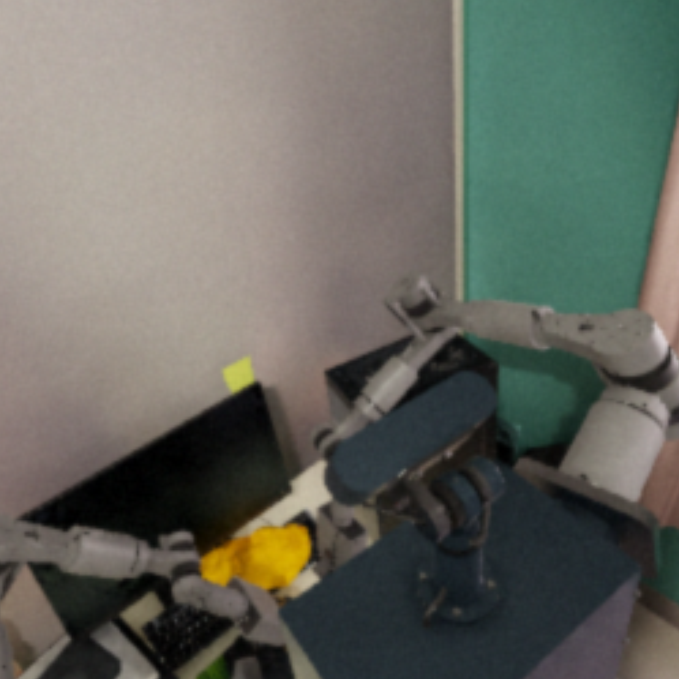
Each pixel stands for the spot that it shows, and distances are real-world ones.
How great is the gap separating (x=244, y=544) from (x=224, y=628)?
0.602ft

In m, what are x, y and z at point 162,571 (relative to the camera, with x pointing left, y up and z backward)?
(0.267, -0.333, -0.897)

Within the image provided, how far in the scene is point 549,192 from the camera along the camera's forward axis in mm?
1551

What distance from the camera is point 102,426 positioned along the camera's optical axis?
1.240 m

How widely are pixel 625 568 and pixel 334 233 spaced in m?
1.058

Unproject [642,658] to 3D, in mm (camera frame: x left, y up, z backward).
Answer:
(-879, -920, -1919)

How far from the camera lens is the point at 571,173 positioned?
4.857ft

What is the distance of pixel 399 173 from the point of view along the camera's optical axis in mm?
1527

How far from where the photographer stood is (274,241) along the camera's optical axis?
4.411 ft

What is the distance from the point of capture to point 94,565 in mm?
793

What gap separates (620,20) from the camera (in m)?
1.227

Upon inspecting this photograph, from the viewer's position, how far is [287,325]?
1.479 m

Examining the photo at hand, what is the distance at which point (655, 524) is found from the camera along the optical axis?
614 mm

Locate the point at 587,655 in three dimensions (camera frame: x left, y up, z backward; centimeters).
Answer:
(-21.0, -26.7, -55.9)
